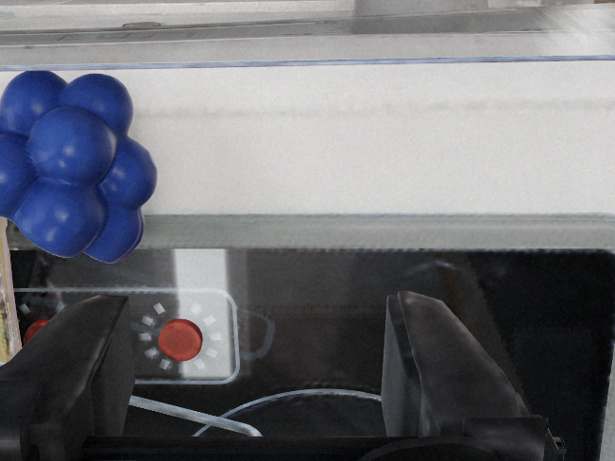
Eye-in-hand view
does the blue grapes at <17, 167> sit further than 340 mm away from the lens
no

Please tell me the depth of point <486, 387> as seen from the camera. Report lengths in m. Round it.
0.14 m

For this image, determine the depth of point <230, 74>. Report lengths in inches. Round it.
8 in

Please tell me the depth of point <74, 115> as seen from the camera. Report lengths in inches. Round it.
7 in

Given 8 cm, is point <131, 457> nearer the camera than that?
no

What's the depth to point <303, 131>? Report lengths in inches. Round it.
9 in

